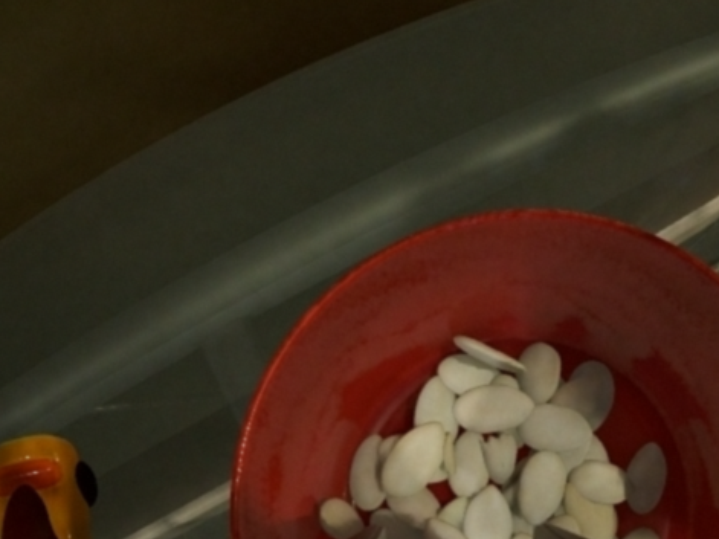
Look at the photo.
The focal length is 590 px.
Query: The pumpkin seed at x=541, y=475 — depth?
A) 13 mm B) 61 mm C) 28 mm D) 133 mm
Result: D) 133 mm
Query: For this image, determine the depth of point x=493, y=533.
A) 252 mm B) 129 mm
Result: B) 129 mm
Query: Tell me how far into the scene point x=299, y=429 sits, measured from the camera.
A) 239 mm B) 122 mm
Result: B) 122 mm
